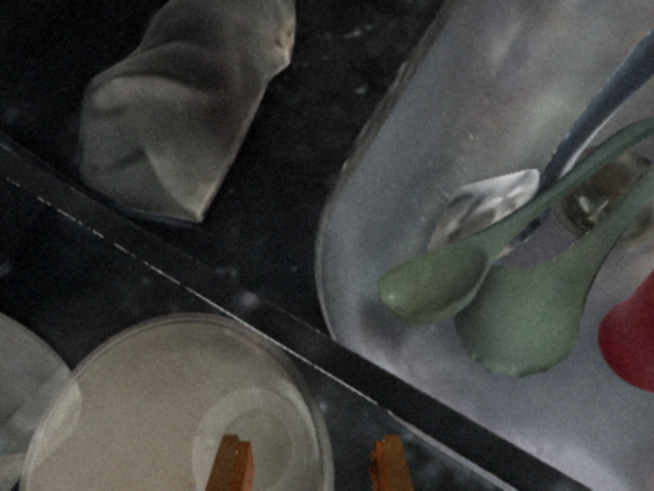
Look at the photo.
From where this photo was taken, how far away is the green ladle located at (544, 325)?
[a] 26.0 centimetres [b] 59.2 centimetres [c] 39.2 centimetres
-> [a] 26.0 centimetres
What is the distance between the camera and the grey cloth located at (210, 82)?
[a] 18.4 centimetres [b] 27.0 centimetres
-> [a] 18.4 centimetres
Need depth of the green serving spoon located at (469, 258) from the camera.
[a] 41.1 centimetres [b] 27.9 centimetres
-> [b] 27.9 centimetres
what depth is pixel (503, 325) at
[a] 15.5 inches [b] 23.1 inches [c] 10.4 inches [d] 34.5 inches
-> [c] 10.4 inches
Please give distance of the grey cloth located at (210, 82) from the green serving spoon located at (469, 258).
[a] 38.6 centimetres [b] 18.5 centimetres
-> [b] 18.5 centimetres
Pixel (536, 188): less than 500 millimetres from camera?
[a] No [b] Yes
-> [b] Yes
